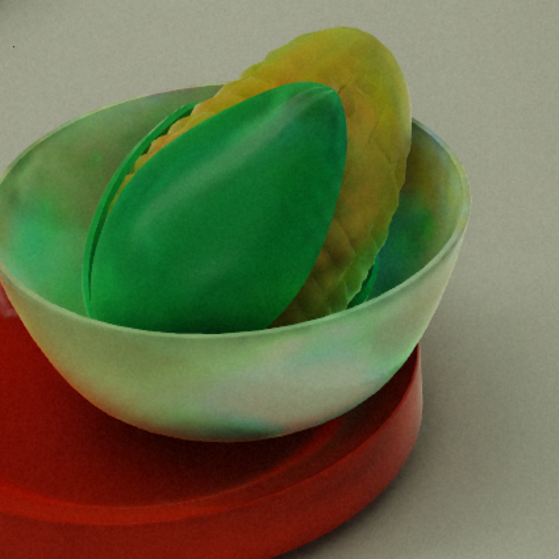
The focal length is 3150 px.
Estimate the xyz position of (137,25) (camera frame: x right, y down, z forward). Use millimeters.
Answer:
(-30, -54, 669)

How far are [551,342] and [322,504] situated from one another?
0.230 ft

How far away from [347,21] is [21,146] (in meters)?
0.08

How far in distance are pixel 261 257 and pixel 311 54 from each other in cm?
4.2

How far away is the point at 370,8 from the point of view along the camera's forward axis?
2.198ft

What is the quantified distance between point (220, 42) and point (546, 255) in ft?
0.35

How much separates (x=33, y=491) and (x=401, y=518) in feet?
0.20

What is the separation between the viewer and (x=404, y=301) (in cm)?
50.0

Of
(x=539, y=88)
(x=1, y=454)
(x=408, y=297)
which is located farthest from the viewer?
(x=539, y=88)

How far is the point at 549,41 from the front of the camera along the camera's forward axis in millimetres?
653

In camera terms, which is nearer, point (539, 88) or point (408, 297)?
point (408, 297)

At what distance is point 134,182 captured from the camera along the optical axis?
51.3 centimetres

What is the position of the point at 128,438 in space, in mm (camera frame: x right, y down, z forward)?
(-26, 27, 536)

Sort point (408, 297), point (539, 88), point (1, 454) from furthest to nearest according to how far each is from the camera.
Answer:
point (539, 88), point (1, 454), point (408, 297)

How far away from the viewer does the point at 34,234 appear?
0.54m

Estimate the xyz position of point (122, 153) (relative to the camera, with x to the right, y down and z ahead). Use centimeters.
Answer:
(-2.8, -2.2, 55.5)

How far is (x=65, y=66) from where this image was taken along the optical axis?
65.6 cm

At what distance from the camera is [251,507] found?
501 millimetres

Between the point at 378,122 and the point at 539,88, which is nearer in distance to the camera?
the point at 378,122

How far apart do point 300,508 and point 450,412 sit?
4.8 cm

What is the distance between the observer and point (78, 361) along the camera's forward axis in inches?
19.89

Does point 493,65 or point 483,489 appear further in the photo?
point 493,65

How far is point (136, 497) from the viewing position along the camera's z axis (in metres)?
0.52
